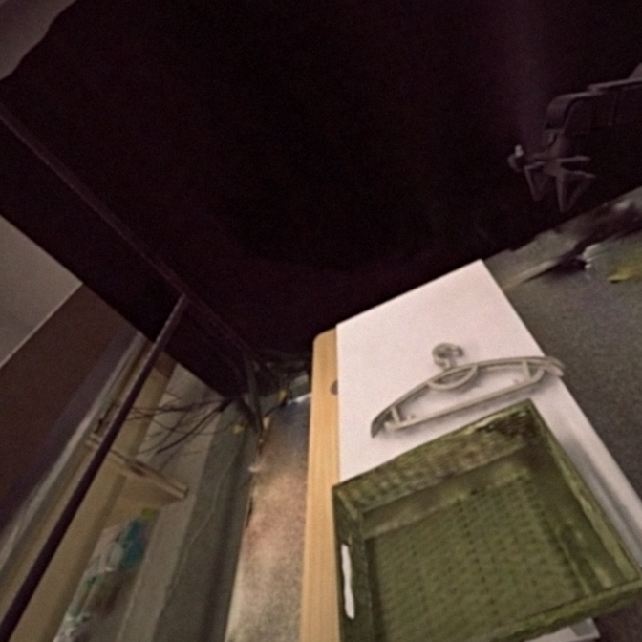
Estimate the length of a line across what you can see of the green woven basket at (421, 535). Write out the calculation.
True size ≈ 40.3 cm
Edges: (336, 590), (594, 496)
Apparent size = √((594 - 336)² + (590 - 496)²) = 275 px
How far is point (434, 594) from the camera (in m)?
0.578
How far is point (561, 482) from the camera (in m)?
0.602
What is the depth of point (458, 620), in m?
0.543
